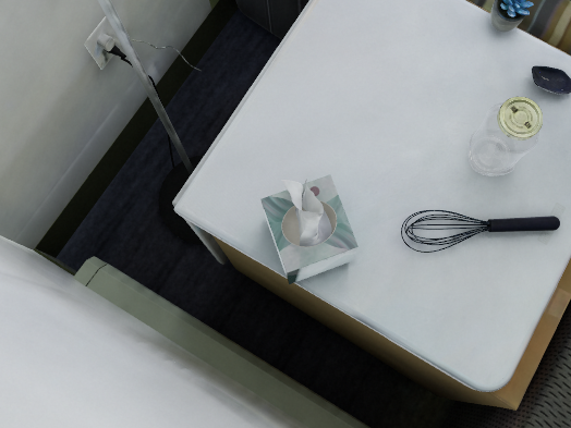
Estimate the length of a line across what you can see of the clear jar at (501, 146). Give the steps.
Physical size ~ 8.0 cm
Edge pixels: (478, 128), (518, 160)
Size in the image = sqrt((518 - 478)**2 + (160 - 128)**2) = 51 px
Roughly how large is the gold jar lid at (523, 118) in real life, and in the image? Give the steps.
Physical size ~ 6.7 cm
Edge pixels: (496, 118), (542, 118)
Size in the image = 542 - 496 = 46 px
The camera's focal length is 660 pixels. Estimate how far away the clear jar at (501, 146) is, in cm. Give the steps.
Distance from the camera = focal length * physical size / size in the image = 660 * 8.0 / 51 = 103.5 cm
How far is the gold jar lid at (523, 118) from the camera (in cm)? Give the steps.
Distance from the camera = focal length * physical size / size in the image = 660 * 6.7 / 46 = 96.1 cm
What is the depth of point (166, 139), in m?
1.828
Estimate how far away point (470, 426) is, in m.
1.382
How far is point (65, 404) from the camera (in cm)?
42.7
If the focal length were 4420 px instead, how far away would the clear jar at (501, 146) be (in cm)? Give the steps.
Distance from the camera = focal length * physical size / size in the image = 4420 * 8.0 / 51 = 693.3 cm
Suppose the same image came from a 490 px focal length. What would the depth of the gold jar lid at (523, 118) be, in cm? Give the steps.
Distance from the camera = focal length * physical size / size in the image = 490 * 6.7 / 46 = 71.4 cm
